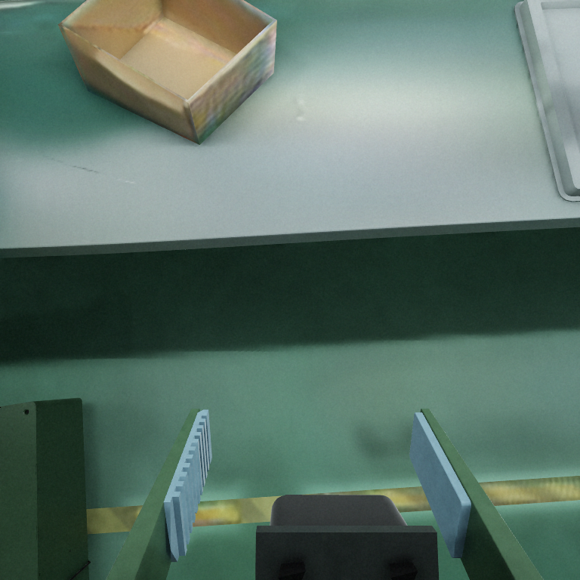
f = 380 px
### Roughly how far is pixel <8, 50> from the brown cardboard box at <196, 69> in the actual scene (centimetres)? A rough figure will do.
27

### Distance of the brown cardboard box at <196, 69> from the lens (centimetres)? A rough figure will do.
53

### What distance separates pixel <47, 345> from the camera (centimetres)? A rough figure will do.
109

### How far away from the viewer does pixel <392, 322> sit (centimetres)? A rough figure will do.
112

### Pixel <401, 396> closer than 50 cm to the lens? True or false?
False.

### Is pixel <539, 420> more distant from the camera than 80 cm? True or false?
True.

